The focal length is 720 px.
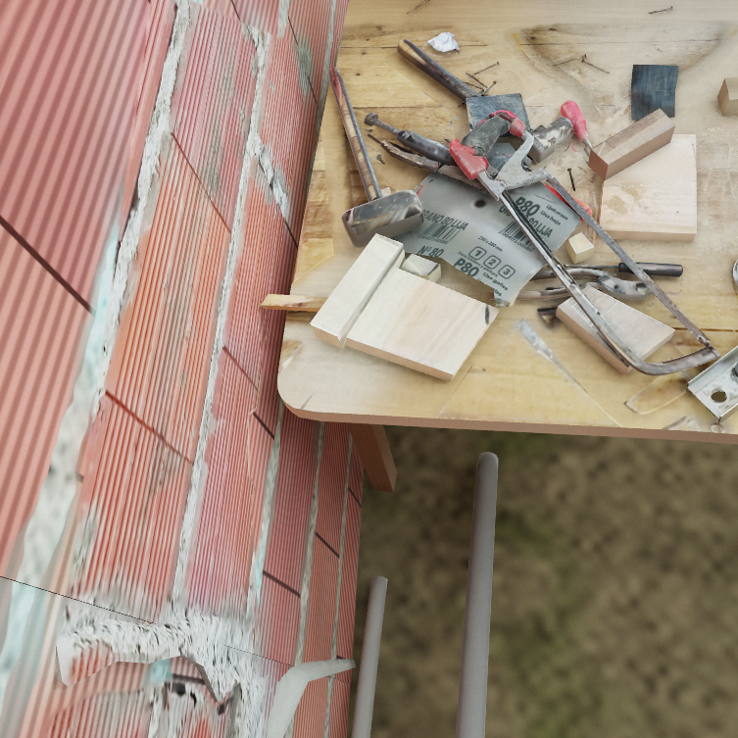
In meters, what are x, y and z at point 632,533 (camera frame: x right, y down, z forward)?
(0.559, 0.349, 1.529)

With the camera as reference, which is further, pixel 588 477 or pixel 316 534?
pixel 588 477

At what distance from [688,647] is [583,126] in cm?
102.4

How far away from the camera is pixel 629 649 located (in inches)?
56.38

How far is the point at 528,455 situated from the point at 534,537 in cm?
18.6

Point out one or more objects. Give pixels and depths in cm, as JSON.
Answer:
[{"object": "metal channel bar", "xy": [731, 378], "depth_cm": 85.0}, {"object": "hacksaw", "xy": [504, 123], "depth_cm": 102.5}, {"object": "pale wood board", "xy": [408, 330], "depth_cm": 90.7}, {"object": "light board", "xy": [625, 198], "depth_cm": 98.4}, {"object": "pale wood bar", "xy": [331, 313], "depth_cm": 91.2}, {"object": "small offcut", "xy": [585, 250], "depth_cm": 95.1}]

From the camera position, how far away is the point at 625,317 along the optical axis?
90.1cm

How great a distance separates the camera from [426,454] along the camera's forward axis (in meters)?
1.662

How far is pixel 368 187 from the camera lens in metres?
1.012

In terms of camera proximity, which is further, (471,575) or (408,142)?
(471,575)

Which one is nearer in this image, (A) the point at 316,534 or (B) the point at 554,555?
(A) the point at 316,534

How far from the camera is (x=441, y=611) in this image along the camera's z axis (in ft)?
4.946

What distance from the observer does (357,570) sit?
1.561m

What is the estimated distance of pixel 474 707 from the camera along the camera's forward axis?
1182mm

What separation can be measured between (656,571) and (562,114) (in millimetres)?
950

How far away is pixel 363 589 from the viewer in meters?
1.546

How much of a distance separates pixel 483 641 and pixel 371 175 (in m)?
0.814

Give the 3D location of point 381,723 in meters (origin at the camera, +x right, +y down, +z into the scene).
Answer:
(0.025, 0.703, 1.428)
